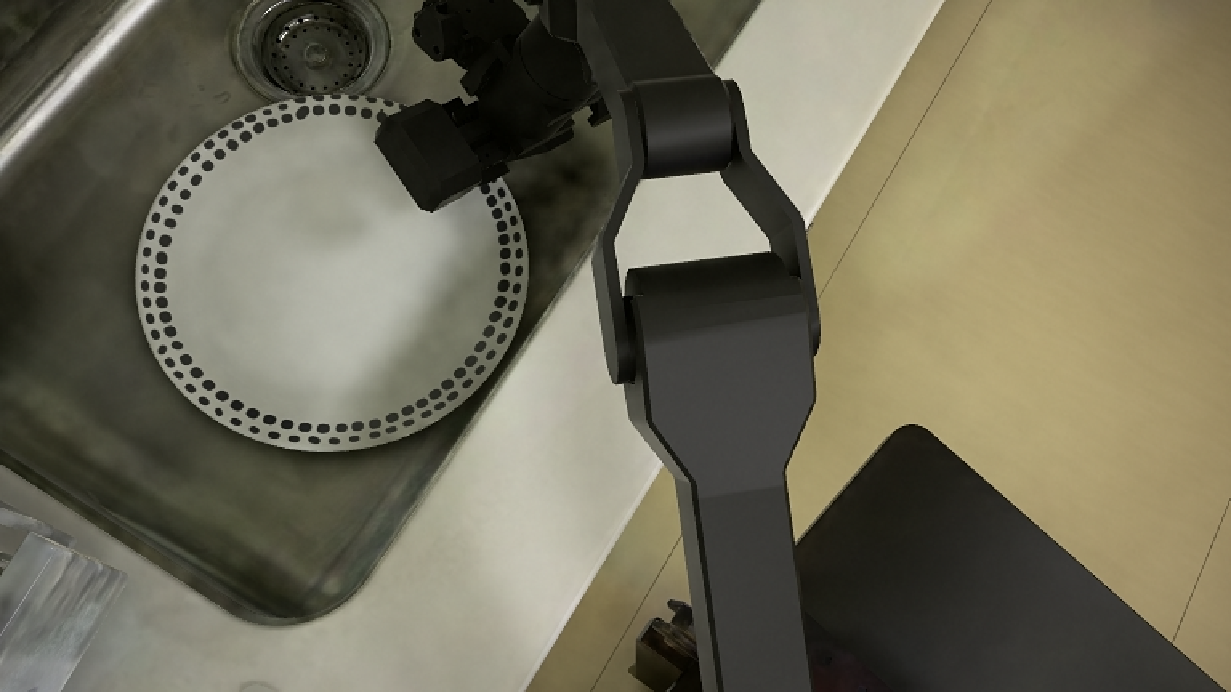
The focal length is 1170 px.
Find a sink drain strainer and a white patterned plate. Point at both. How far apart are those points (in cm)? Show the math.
Sink drain strainer: pixel (326, 50), depth ≈ 89.1 cm
White patterned plate: pixel (358, 332), depth ≈ 80.1 cm
Gap across the image ≈ 22.0 cm
Depth gap = 89.1 - 80.1 = 9.0 cm
Distance = √(gap across the image² + depth gap²) = √(22.0² + 9.0²) = 23.8 cm
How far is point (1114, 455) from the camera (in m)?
1.582
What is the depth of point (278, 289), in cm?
80.5
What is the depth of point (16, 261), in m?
0.795
